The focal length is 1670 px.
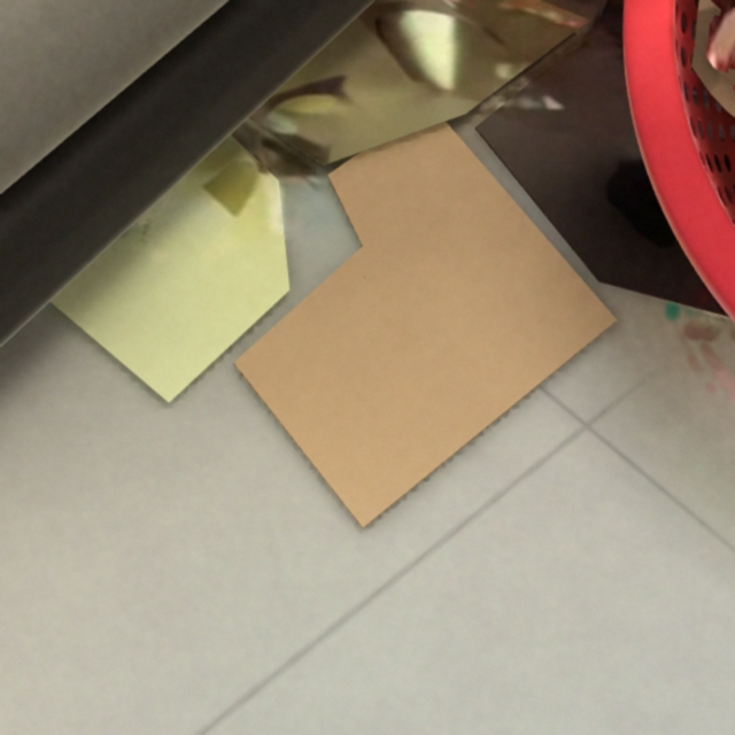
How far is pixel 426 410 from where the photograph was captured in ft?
2.493

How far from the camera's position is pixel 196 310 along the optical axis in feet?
2.561

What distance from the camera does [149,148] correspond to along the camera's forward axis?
72.8cm

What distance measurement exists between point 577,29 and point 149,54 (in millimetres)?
314

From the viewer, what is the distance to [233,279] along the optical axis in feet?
2.606

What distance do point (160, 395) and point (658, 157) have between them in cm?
24.2

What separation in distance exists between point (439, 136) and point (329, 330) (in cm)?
14.7

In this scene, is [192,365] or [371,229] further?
[371,229]

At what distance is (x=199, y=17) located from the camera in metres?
0.723

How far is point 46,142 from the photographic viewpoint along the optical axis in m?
0.663

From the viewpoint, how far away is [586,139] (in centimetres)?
88.3

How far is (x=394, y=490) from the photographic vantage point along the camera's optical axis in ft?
2.397

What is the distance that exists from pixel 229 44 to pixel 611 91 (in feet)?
0.806

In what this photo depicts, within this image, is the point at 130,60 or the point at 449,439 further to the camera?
the point at 449,439

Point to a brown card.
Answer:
(428, 223)

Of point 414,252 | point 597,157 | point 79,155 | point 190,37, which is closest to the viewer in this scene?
point 79,155

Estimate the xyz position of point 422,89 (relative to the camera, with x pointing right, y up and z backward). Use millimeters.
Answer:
(29, 147, -886)

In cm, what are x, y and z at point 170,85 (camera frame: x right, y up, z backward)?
(-8.7, 12.4, -73.6)
